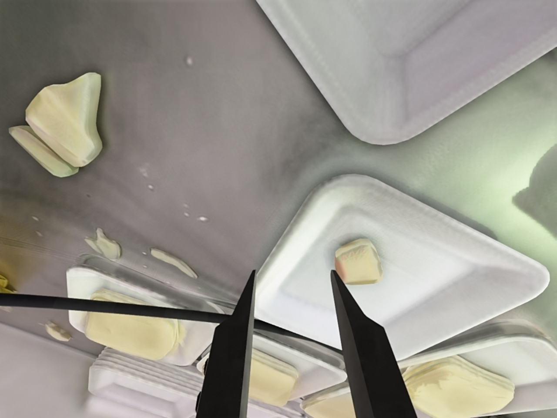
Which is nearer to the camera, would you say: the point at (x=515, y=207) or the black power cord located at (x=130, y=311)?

The point at (x=515, y=207)

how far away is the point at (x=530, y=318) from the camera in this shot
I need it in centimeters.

17.3 cm

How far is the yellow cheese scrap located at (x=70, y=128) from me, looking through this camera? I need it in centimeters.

12.3 cm

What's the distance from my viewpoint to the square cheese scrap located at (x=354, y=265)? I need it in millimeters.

149 mm

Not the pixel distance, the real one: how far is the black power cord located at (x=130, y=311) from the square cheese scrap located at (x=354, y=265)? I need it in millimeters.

174 mm

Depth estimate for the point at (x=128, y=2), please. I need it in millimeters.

95 mm

